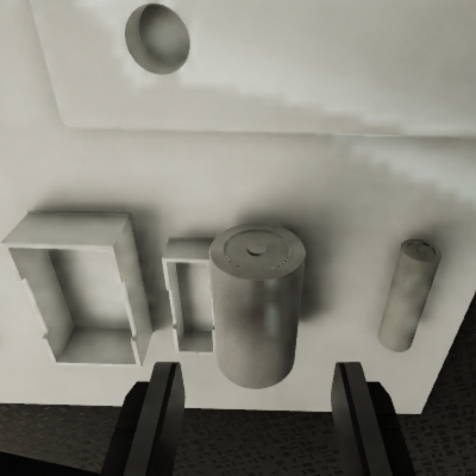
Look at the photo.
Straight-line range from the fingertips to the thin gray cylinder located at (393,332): 0.07 m.
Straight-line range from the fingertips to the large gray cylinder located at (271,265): 0.04 m.
